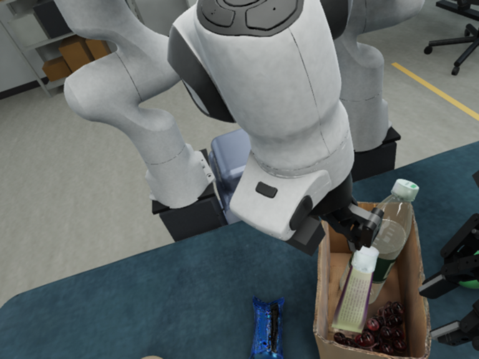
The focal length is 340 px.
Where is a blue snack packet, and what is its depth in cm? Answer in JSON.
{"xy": [271, 339], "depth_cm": 55.3}
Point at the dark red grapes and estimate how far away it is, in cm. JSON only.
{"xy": [390, 313], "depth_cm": 55.0}
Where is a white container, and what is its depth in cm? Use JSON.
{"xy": [348, 302], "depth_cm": 53.3}
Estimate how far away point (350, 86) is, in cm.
76.8
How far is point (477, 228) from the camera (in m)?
0.340
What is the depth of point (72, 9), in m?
0.565
